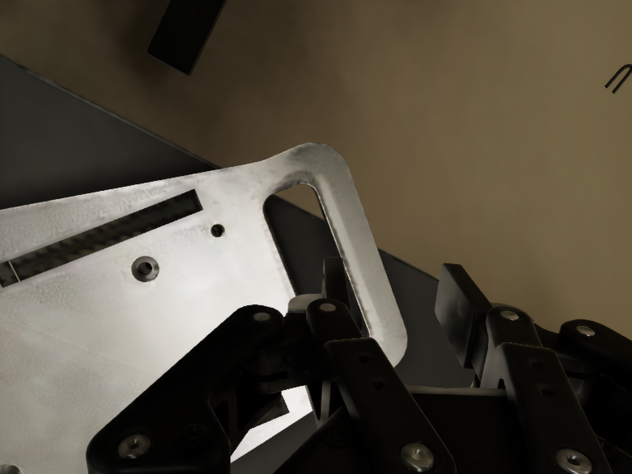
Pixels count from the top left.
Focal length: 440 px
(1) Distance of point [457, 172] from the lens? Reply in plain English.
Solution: The distance between the lens and point [457, 172] is 96.7cm.
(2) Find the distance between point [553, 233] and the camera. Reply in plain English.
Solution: The scene depth at point [553, 233] is 101.5cm.
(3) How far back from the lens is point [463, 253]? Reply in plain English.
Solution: From the look of it, point [463, 253] is 99.6cm from the camera.
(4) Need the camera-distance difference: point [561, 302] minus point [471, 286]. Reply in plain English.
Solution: Along the viewing axis, point [561, 302] lies beyond point [471, 286] by 89.6cm.
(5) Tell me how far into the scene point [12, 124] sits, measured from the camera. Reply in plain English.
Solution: The distance from the camera to point [12, 124] is 21.0cm.
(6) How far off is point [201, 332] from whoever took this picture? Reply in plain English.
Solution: Relative to the camera, point [201, 332] sits at a depth of 21.6cm.
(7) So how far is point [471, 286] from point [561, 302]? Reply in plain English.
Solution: A straight line from point [471, 286] to point [561, 302] would be 104.8cm long.
